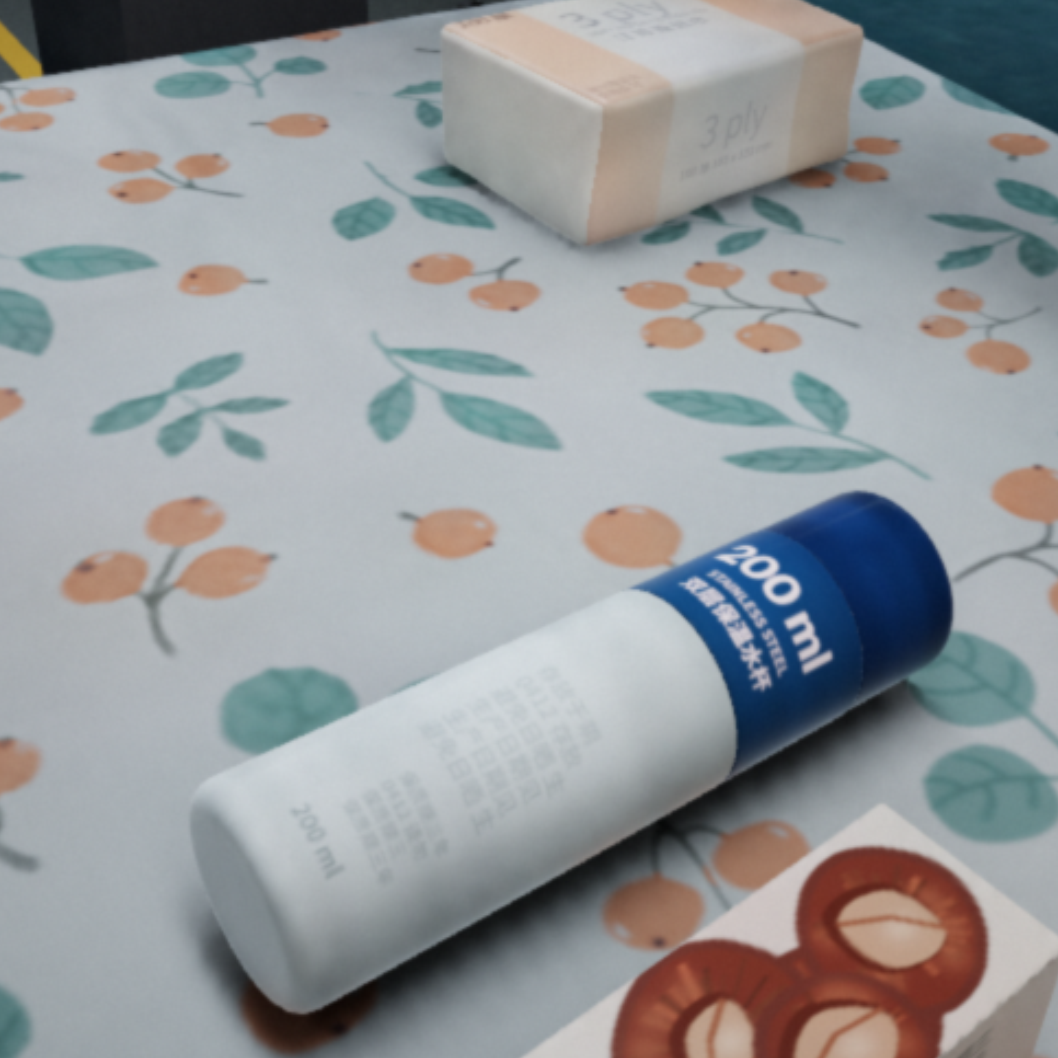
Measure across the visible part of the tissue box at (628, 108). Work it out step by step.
Physical size ≈ 16.7 cm
Endpoints: (444, 152), (860, 53)
Size in pixels = √((860 − 444)² + (152 − 53)²) = 428 px
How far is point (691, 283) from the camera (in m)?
0.557
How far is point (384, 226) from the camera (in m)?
0.578
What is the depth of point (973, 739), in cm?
37.8
